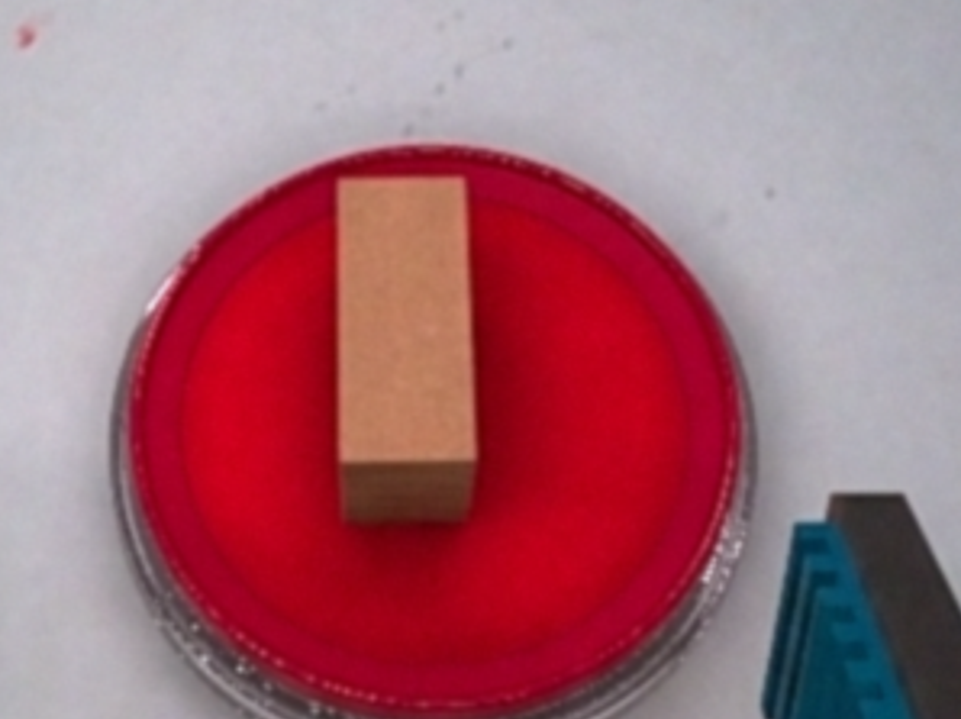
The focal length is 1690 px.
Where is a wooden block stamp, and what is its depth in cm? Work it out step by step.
Location: (407, 246)
Opposite edges: (407, 177), (407, 524)
Size in the image = 524 − 177 = 347 px
Actual size ≈ 4.0 cm
Distance from the camera = focal length × actual size / size in the image = 1690 × 4.0 / 347 = 19.5 cm
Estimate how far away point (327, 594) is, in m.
0.199
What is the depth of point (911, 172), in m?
0.235
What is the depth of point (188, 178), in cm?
23.8
